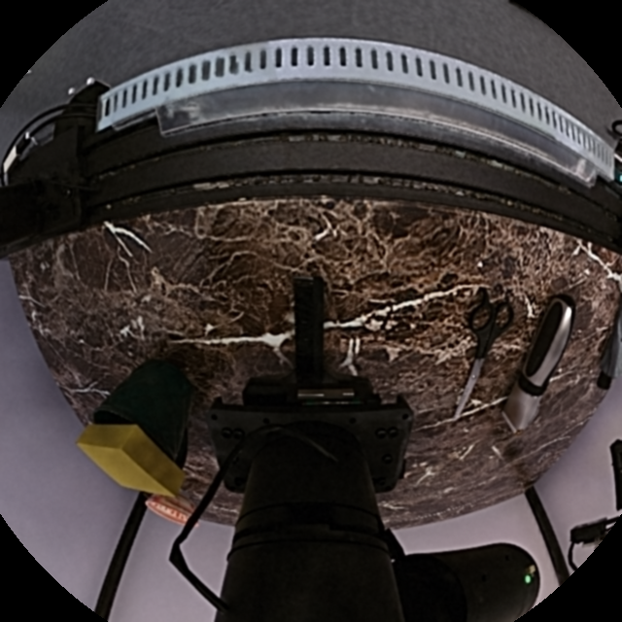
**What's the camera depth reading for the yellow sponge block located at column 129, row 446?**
5.3 inches

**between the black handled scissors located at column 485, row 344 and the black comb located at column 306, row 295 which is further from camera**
the black handled scissors

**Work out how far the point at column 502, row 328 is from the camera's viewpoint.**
7.7 inches

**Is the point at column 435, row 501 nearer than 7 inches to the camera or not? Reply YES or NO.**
NO

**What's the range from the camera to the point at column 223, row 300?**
7.8 inches

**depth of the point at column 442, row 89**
4.6 inches

